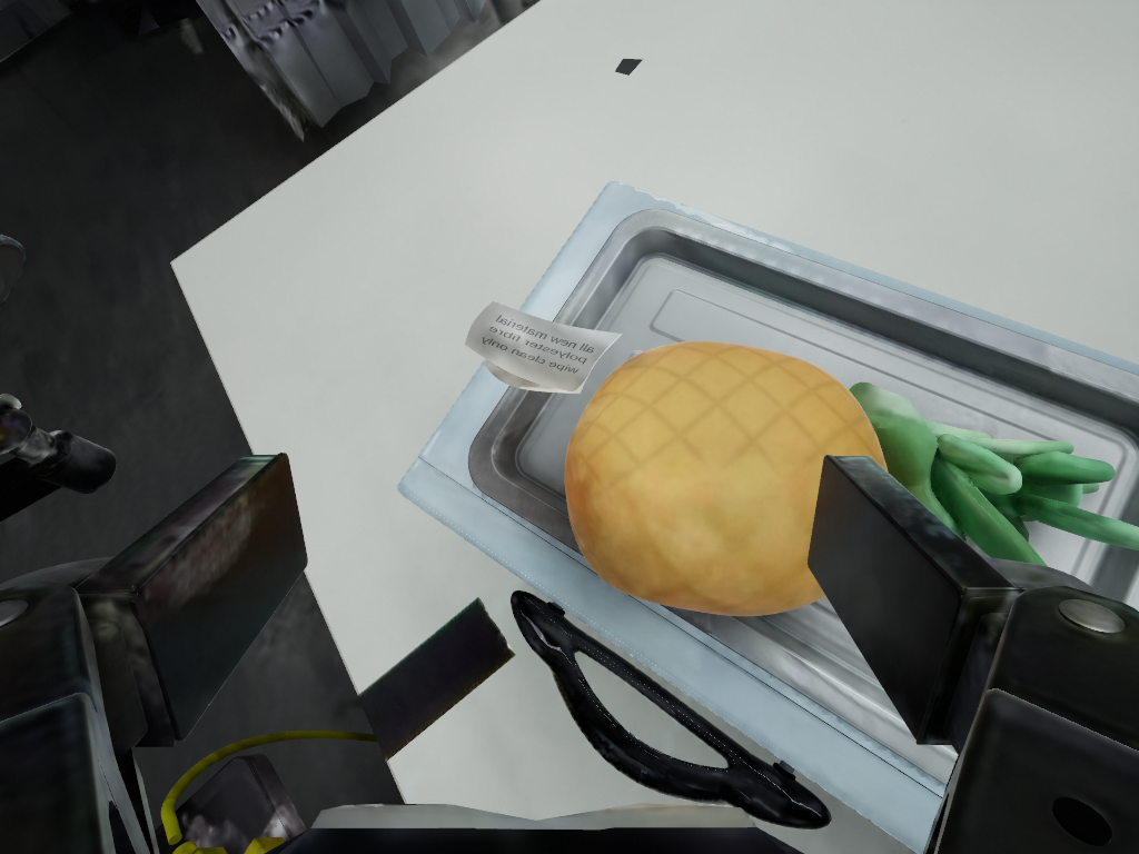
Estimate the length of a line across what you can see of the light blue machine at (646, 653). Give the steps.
Real span: about 20.4 cm
Edge pixels: (423, 446), (830, 823)
Span in pixels = sqrt((830 - 423)^2 + (823 - 446)^2) = 555 px
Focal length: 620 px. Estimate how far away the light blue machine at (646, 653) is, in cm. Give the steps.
Depth = focal length * real span / span in pixels = 620 * 20.4 / 555 = 22.8 cm
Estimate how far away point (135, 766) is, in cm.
6.5
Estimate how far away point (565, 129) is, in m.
0.598
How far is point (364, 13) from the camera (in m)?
1.669
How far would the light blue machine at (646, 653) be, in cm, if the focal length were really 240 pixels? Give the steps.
Depth = focal length * real span / span in pixels = 240 * 20.4 / 555 = 8.8 cm
